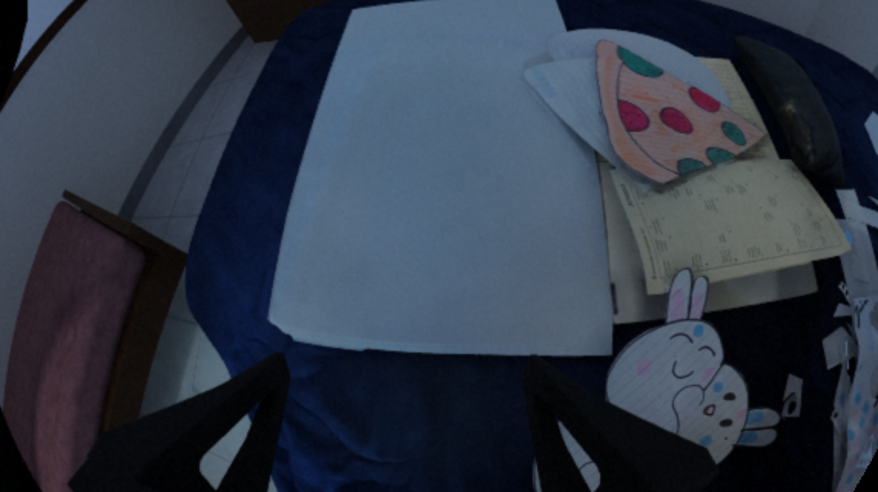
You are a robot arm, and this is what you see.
**Question:** How much should the claw move across and up or down to aim at the white paper sheet at [705, 77]?
**Answer:** 29.8 cm to the right, 13.8 cm up

**Question:** how far to strafe and how far to raise or lower to aim at the grey pencil case at [802, 127]
**Answer:** 32.3 cm to the right, 10.7 cm up

**Question:** To get my fingers lined up with the cream booklet at [679, 223], which way and how far do I move sideways?
**Answer:** 16.7 cm to the right

**Question:** How far should the end effector advance along its axis to be level with the grey pencil case at [802, 127]?
**Answer:** 8.6 cm

